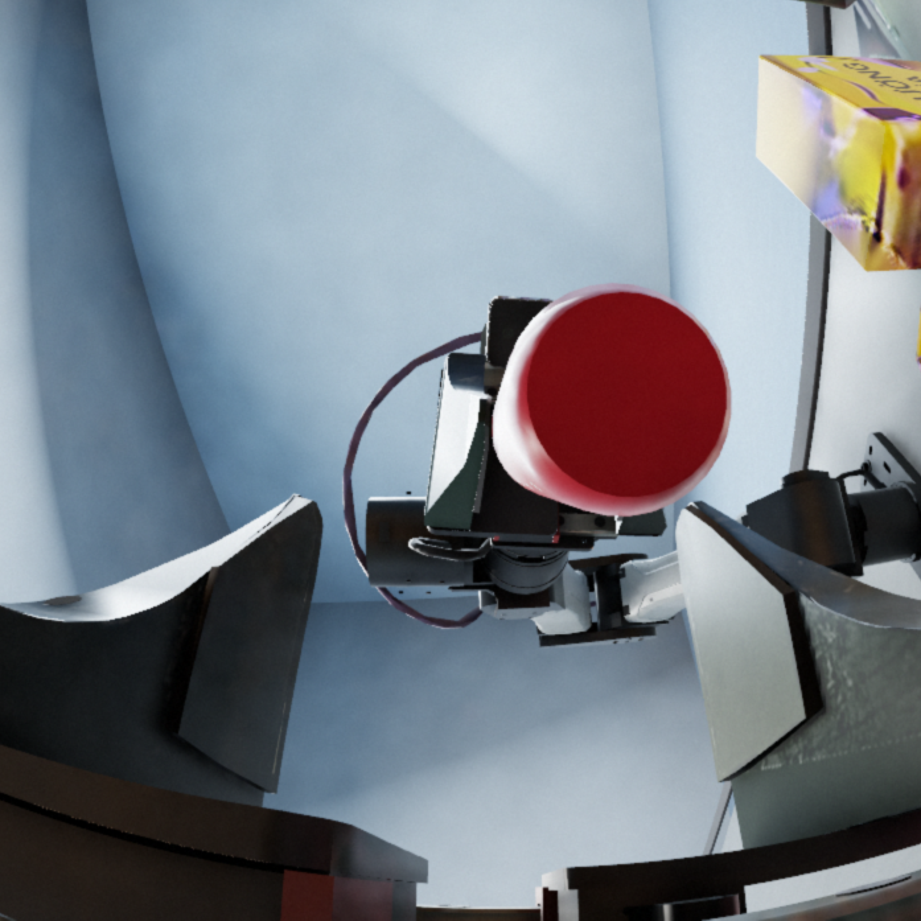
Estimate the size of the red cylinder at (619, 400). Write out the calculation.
Physical size: about 5.5 cm
Opposite edges: (507, 363), (726, 436)
Size in pixels = sqrt((726 - 507)^2 + (436 - 363)^2) = 231 px
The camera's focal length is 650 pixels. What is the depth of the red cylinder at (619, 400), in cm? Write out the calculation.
Depth = focal length * physical size / size in pixels = 650 * 5.5 / 231 = 15.5 cm
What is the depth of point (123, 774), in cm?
6.3
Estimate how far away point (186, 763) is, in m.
0.08
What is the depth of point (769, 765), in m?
0.10
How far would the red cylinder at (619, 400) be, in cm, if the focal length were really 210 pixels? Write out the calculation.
Depth = focal length * physical size / size in pixels = 210 * 5.5 / 231 = 5.0 cm
